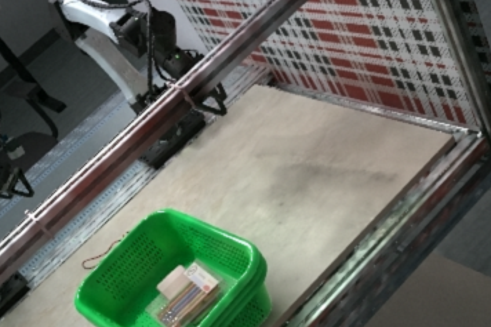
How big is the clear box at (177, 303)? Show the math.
Real size ≈ 13.8 cm
Opposite edges: (158, 323), (213, 270)
Size in pixels = √((213 - 158)² + (323 - 270)²) = 76 px
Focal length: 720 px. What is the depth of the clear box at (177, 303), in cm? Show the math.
Depth = focal length · real size / size in pixels = 720 · 13.8 / 76 = 130.7 cm
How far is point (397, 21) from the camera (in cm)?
135.1
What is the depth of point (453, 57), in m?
1.26
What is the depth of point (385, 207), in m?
1.32
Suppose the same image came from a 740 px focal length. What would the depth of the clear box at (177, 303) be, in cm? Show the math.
Depth = focal length · real size / size in pixels = 740 · 13.8 / 76 = 134.4 cm
